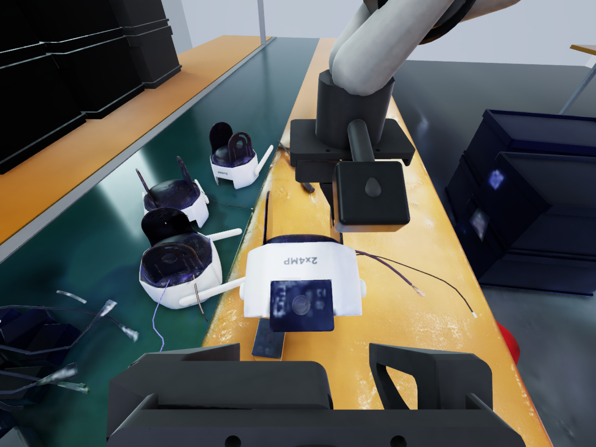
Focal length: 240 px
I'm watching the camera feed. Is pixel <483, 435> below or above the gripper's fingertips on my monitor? below
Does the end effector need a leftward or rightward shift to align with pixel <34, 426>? left
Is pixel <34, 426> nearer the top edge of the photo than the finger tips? no
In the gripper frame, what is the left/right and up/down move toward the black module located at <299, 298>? 0.3 cm to the left / 2.4 cm up
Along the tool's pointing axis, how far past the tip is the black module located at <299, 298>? about 4.5 cm
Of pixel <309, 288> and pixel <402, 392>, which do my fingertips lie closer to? pixel <309, 288>
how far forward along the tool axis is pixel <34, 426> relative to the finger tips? about 14.9 cm
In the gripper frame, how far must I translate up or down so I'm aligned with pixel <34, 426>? 16.3 cm down
